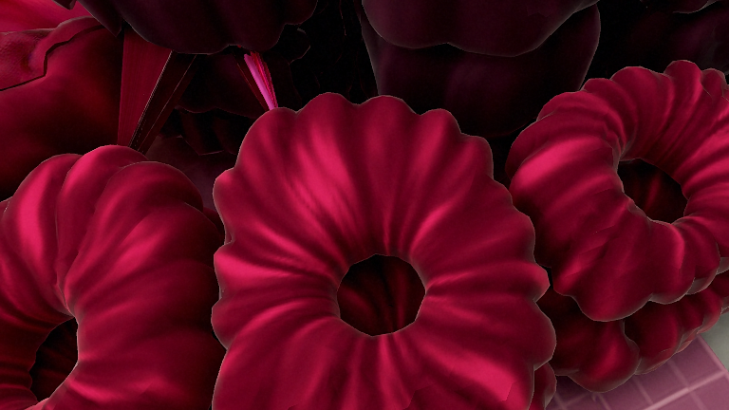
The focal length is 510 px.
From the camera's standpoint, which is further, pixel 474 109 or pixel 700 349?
pixel 700 349

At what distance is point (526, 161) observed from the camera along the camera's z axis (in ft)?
0.402

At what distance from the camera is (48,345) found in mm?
147

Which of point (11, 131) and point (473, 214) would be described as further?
point (11, 131)

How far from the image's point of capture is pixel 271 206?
12.0 centimetres

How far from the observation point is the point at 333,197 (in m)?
0.119

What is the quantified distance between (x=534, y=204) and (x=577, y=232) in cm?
1.3

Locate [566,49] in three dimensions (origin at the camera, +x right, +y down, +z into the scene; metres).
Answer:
(0.054, -0.041, 0.134)

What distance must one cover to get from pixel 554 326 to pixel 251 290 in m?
0.084

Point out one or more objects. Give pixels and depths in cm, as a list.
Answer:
- red scrunchie ring (332, 153): 12.4 cm

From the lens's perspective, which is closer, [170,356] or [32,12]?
[170,356]

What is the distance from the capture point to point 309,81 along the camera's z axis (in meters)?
0.171

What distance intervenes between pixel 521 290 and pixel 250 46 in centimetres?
9.7

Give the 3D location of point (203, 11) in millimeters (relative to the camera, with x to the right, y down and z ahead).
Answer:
(-42, -50, 131)

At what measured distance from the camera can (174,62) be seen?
0.148 meters

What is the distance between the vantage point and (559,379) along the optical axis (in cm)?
16.5

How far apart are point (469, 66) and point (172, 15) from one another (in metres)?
0.078

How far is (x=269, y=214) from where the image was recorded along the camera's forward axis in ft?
0.390
